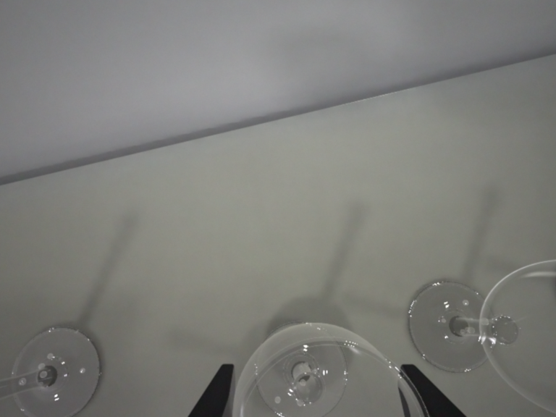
What distance separates the spot at pixel (x=274, y=130) from the camera? Use mm. Format: JSON Answer: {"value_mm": 278}
What depth would a depth sensor at the camera report for the spot at pixel (x=365, y=170)? Use mm. Format: JSON Answer: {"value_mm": 270}
The spot at pixel (x=229, y=352) — depth? Use mm. Format: JSON Answer: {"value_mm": 238}
Measure how far the spot at pixel (x=365, y=170) and the spot at pixel (x=229, y=352) are from each other. Use mm. Format: JSON Answer: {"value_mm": 153}
Next, the distance between the spot at pixel (x=27, y=201) and the spot at pixel (x=407, y=206). Use mm. Format: JSON Answer: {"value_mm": 265}
